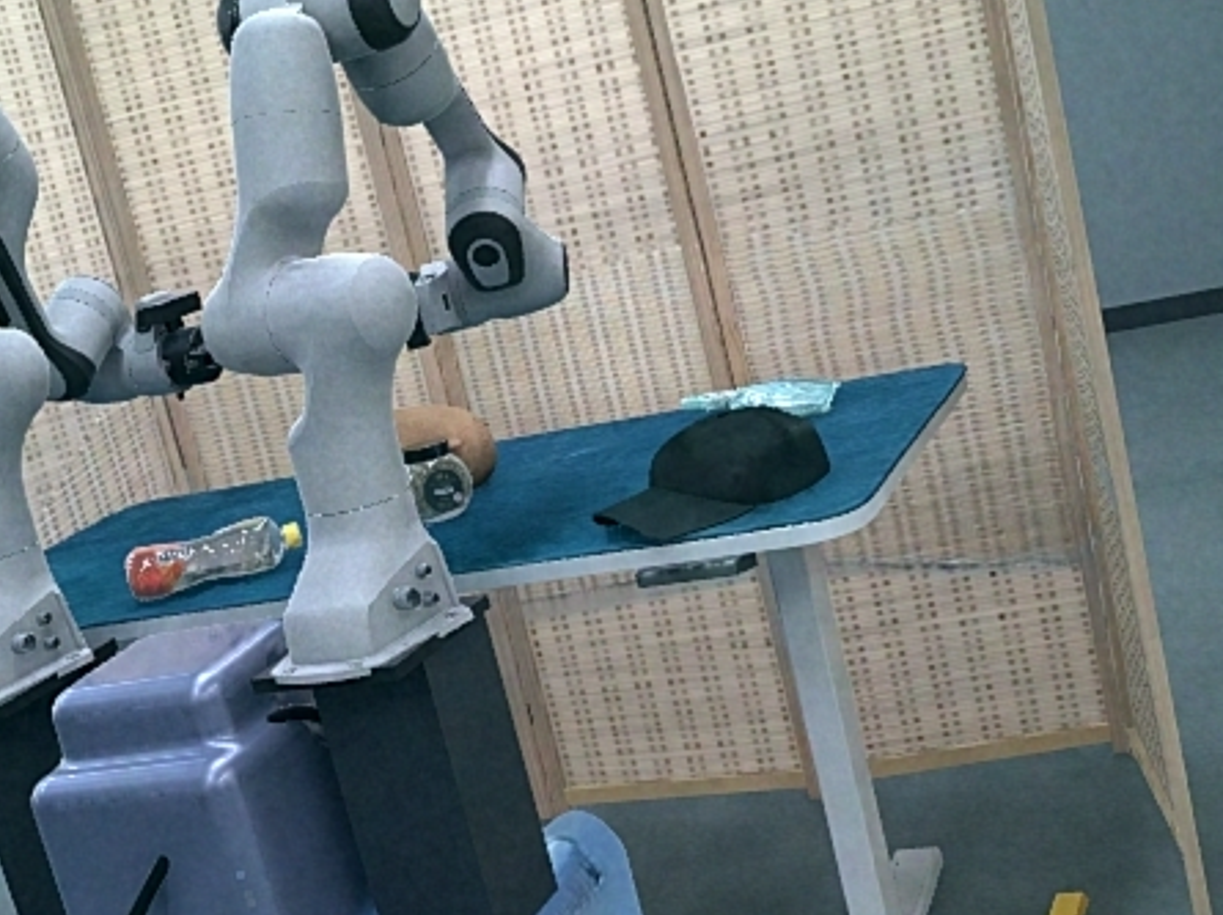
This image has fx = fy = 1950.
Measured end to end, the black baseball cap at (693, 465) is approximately one foot.
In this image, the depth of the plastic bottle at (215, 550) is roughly eight feet.
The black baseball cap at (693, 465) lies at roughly seven feet from the camera.
